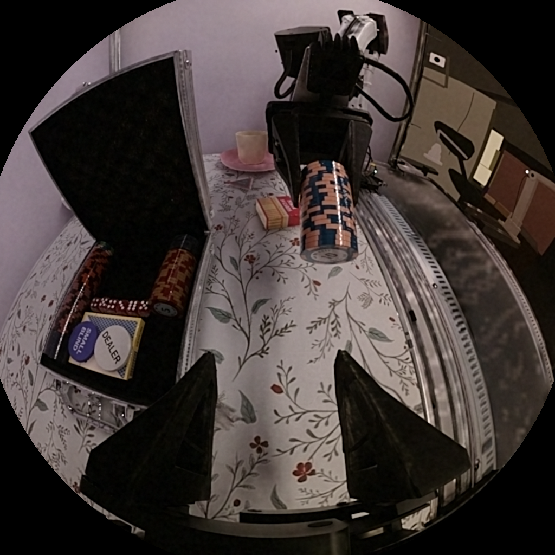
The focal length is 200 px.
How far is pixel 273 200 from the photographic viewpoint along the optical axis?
32.7cm

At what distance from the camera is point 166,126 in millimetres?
131

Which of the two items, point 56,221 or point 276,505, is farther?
point 56,221

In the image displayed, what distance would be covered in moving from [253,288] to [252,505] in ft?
0.747

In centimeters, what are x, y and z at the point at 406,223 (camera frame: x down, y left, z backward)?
(-11.4, -27.0, -35.8)

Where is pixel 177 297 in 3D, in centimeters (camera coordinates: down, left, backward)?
(1.9, 9.4, -17.5)

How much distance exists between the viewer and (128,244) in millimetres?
231

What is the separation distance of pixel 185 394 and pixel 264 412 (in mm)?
118

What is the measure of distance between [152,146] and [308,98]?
157 mm

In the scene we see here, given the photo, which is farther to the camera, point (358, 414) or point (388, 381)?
point (388, 381)

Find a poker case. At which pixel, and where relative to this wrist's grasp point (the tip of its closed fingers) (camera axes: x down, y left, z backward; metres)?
(139, 163), offset (-0.168, 0.150, -0.066)

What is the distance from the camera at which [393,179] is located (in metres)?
0.533

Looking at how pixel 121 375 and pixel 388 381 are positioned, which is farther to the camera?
pixel 388 381

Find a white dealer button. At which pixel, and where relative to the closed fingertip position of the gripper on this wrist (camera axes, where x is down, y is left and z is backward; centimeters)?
(116, 339), offset (1.5, 15.2, -4.9)

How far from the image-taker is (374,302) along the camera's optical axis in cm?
23.2

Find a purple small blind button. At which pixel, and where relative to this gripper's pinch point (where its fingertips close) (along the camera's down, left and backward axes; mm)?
[84, 338], offset (20, 200, -41)

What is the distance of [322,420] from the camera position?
14.5 cm

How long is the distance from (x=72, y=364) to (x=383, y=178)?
2.592ft

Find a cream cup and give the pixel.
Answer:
(256,145)

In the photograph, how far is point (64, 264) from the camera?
235mm

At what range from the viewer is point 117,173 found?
16.3 centimetres
